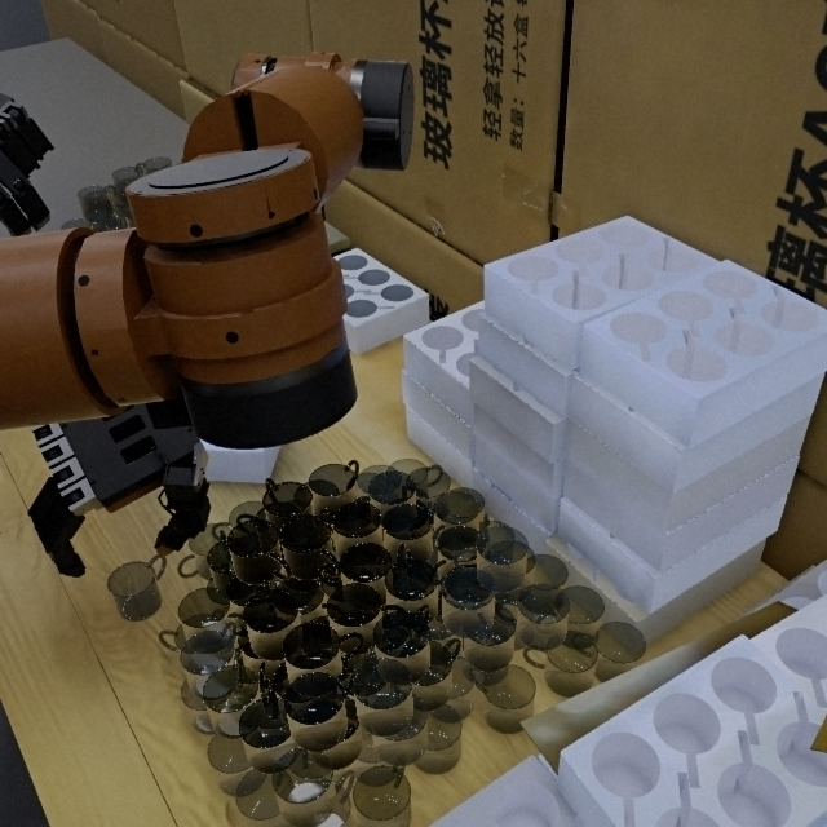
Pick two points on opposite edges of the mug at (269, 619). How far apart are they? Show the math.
True span ≈ 6.7 cm
Opposite edges: (254, 653), (283, 590)
Span in the image = √((283 - 254)² + (653 - 590)²) = 69 px
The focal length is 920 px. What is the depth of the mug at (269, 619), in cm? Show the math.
Distance from the camera = focal length · true span / span in the image = 920 · 6.7 / 69 = 89.3 cm
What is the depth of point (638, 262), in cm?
101.0
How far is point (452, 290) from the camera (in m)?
1.50
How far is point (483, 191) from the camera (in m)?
1.34
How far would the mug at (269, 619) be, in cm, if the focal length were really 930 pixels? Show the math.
Distance from the camera = focal length · true span / span in the image = 930 · 6.7 / 69 = 90.3 cm
